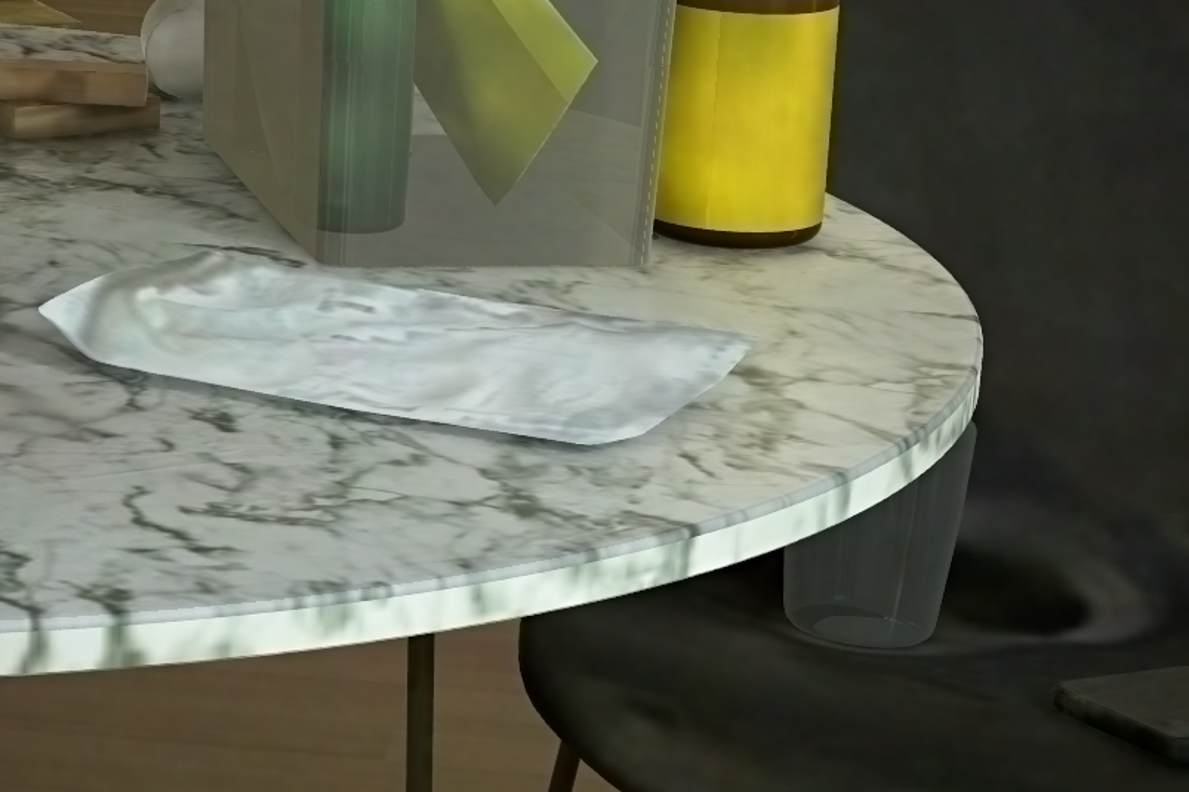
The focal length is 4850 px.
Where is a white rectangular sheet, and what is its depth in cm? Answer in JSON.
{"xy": [413, 363], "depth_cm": 179.8}
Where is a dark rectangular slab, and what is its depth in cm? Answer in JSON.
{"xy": [1129, 717], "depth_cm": 232.9}
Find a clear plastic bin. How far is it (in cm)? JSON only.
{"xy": [403, 150], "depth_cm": 196.8}
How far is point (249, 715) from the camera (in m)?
3.761
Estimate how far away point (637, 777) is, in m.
2.251
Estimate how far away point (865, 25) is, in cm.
262.0
